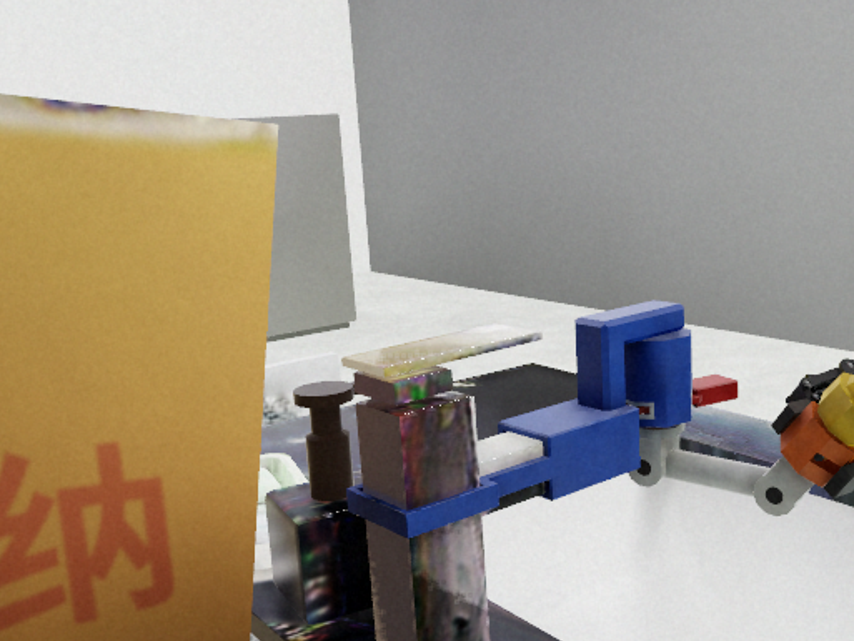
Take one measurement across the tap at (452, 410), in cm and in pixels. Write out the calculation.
Physical size ≈ 8.0 cm
Opposite edges: (436, 336), (469, 489)
Size in pixels = √((469 - 436)² + (489 - 336)²) = 157 px
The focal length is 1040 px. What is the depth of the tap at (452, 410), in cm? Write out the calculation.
Depth = focal length · physical size / size in pixels = 1040 · 8.0 / 157 = 53.0 cm
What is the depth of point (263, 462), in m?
0.826
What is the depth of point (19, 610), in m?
0.468
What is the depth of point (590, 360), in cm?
57.9
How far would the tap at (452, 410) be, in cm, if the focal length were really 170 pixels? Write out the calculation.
Depth = focal length · physical size / size in pixels = 170 · 8.0 / 157 = 8.7 cm
